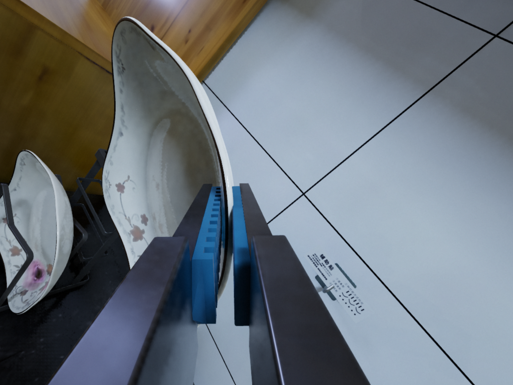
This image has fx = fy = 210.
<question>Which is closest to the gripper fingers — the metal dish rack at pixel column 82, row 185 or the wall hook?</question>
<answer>The wall hook is the closer one.</answer>
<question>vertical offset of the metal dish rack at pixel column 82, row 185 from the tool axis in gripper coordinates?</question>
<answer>It's 7.3 cm down.</answer>
